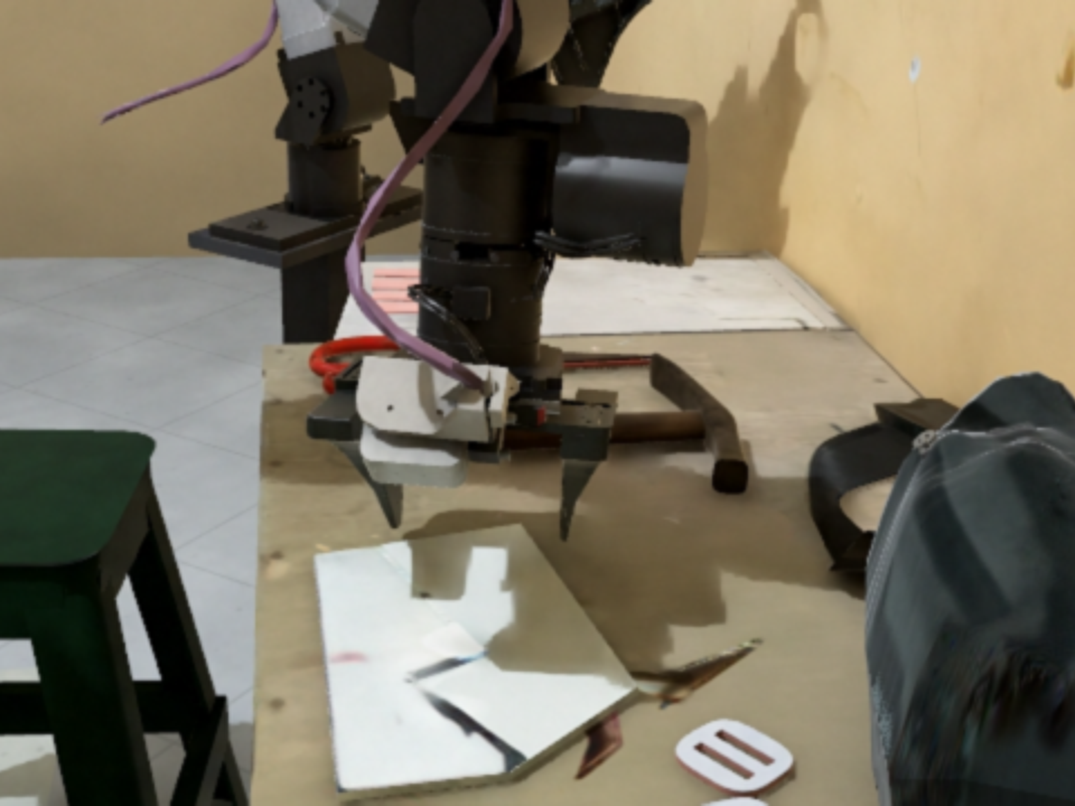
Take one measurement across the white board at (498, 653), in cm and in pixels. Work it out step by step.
Actual span ~ 12.4 cm
Edge pixels: (324, 675), (604, 641)
Span in the image = sqrt((604 - 324)**2 + (675 - 641)**2) = 282 px
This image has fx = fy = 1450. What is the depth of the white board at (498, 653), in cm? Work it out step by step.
Distance = focal length * actual span / span in the image = 1450 * 12.4 / 282 = 63.8 cm
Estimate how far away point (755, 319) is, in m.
1.115
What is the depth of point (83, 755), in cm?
114.8
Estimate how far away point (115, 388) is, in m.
2.507
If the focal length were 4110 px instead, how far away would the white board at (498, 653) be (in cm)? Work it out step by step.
Distance = focal length * actual span / span in the image = 4110 * 12.4 / 282 = 180.7 cm
